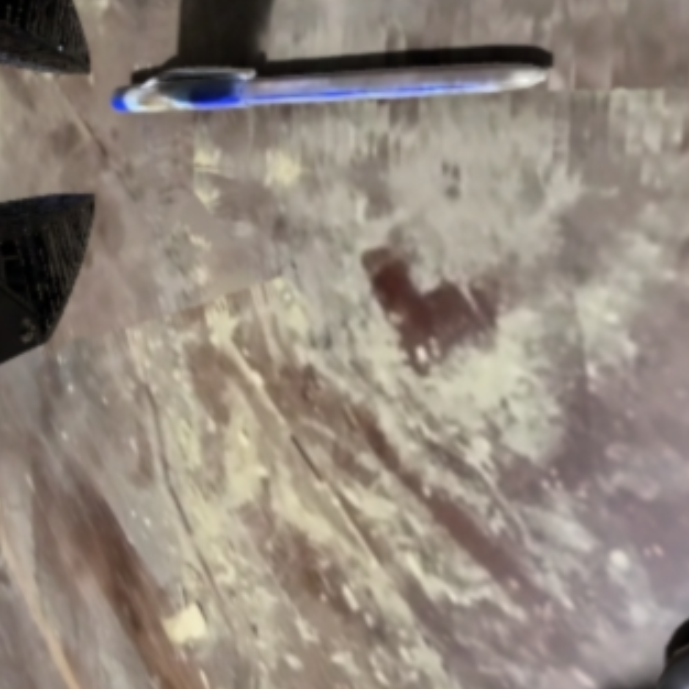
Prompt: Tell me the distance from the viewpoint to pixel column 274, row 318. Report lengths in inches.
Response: 9.0

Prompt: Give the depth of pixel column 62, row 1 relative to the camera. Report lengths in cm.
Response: 15.4

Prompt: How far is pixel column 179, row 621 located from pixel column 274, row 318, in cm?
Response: 13.3

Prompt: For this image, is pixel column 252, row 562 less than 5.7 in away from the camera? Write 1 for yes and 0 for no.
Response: 0

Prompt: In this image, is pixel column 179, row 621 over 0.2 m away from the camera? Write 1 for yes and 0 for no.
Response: 1

